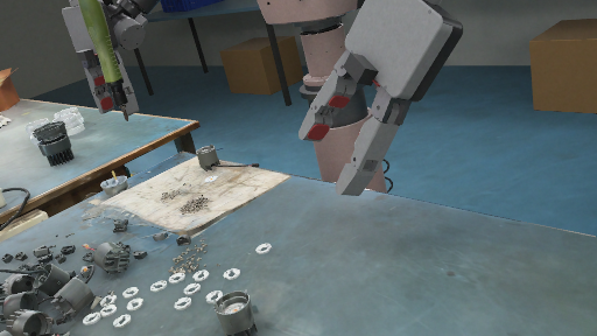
distance the grey cylindrical housing seen at x=74, y=291 and the dark grey finned housing seen at x=56, y=153
859mm
Is the off-white board seen at x=166, y=217 more remote from the camera than the dark grey finned housing seen at x=56, y=153?
No
Please identify which of the grey cylindrical housing seen at x=74, y=291 and the surface at x=176, y=169 is nearest the camera.
The grey cylindrical housing seen at x=74, y=291
does the grey lamp housing seen at x=208, y=152 sit further than 3000mm away from the lens
No
